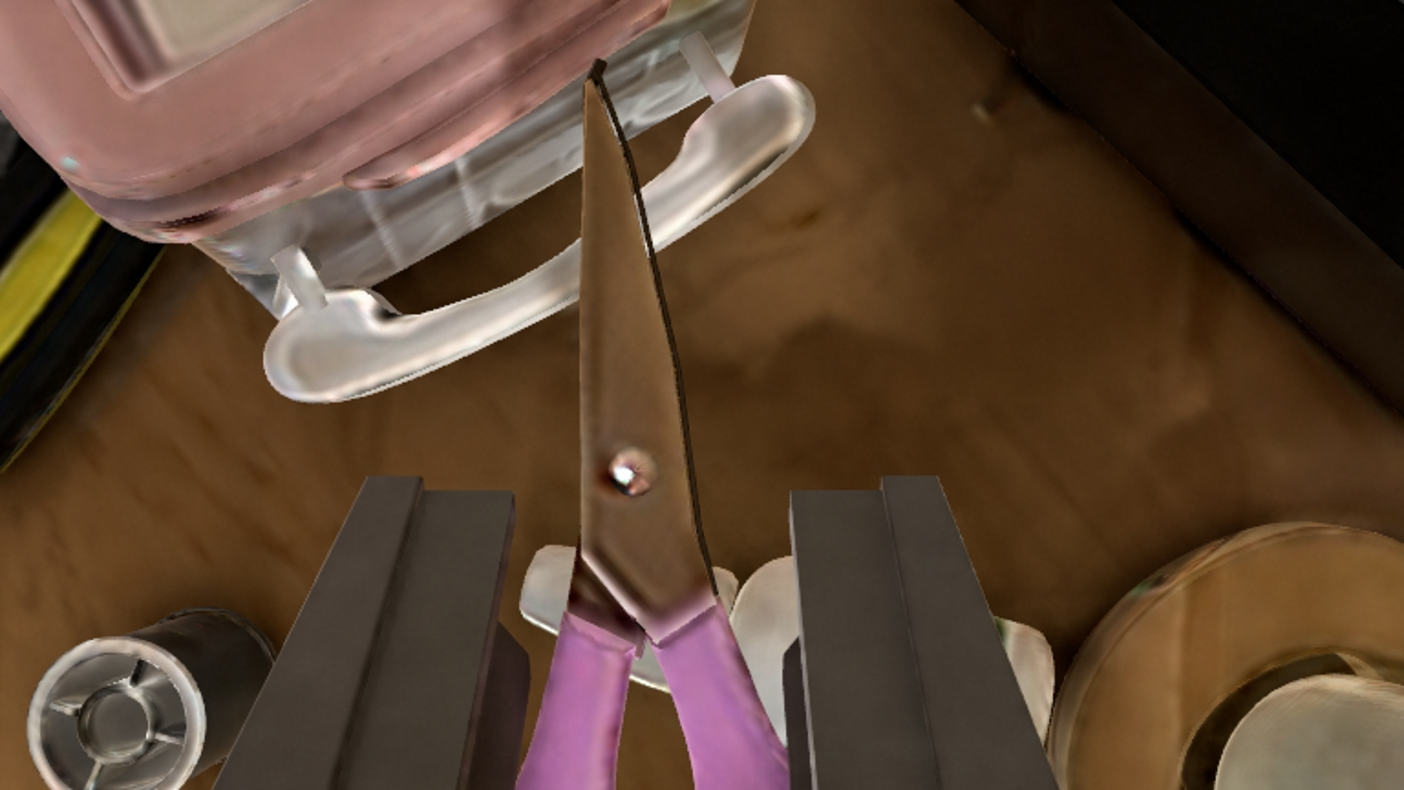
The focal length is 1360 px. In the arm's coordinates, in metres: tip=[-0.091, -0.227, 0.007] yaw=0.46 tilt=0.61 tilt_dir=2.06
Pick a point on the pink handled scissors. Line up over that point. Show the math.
Pink handled scissors: pixel (642, 492)
Spot straight below the gripper: (657, 594)
Error right in the picture ≈ -0.001 m
Error up in the picture ≈ 0.009 m
Picture right, in the arm's axes = (cos(yaw), sin(yaw)) = (cos(0.46), sin(0.46)) = (0.896, 0.444)
Picture up, in the arm's axes = (-sin(yaw), cos(yaw)) = (-0.444, 0.896)
Move = error right · picture right + error up · picture up = -0.001 · (0.896, 0.444) + 0.009 · (-0.444, 0.896) = (-0.005, 0.008) m
New position = tip + move = (-0.091, -0.227) + (-0.005, 0.008) = (-0.096, -0.219) m
Distance to move = √((-0.005)² + 0.008²) = 0.009 m
Lined up before the move (within 0.02 m)? 0.009 < 0.02, so yes
